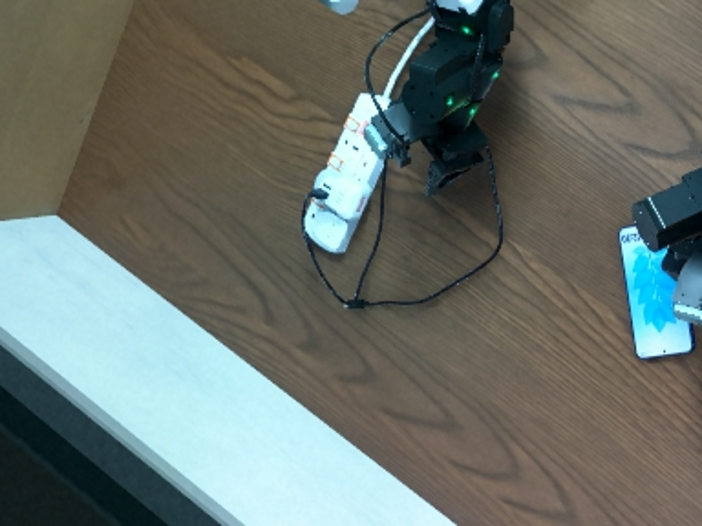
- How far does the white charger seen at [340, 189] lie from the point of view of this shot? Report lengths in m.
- Roughly 3.21m
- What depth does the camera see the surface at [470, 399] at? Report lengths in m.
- Roughly 3.19m
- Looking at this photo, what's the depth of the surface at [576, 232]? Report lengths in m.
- Roughly 3.09m
